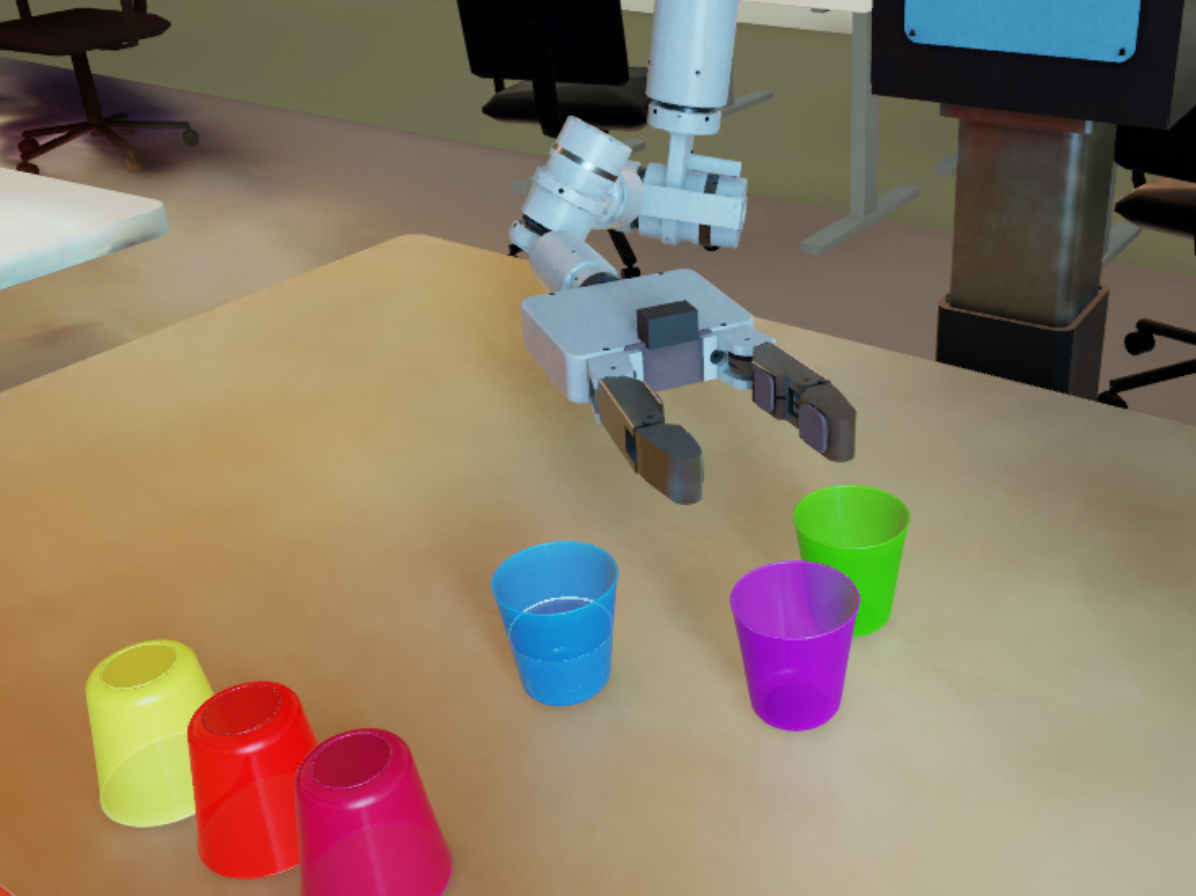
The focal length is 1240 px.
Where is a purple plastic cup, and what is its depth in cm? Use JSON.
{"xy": [778, 611], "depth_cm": 79.4}
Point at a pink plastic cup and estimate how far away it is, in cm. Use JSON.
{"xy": [382, 802], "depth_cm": 61.6}
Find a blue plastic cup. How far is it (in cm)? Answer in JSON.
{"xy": [548, 647], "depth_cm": 75.4}
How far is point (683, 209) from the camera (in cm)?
141.0
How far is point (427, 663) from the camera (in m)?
0.83
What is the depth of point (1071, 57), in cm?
107.4
